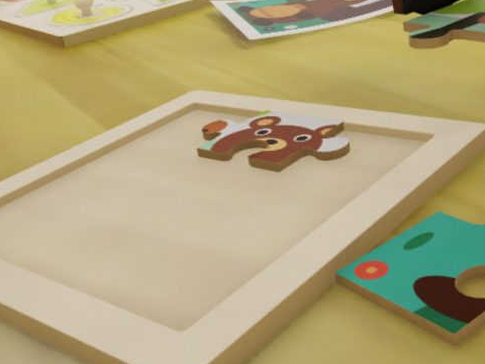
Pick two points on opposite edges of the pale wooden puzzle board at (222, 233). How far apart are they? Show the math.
Real size ~ 11.3 cm
Edge pixels: (21, 329), (460, 121)
Apparent size = sqrt((460 - 21)**2 + (329 - 121)**2) = 486 px
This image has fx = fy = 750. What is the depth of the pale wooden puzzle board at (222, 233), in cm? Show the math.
Distance from the camera = focal length * real size / apparent size = 750 * 11.3 / 486 = 17.4 cm
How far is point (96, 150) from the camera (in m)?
0.21
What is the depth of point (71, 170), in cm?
20.8
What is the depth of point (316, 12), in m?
0.35
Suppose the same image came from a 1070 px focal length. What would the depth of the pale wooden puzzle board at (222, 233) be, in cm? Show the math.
Distance from the camera = focal length * real size / apparent size = 1070 * 11.3 / 486 = 24.9 cm
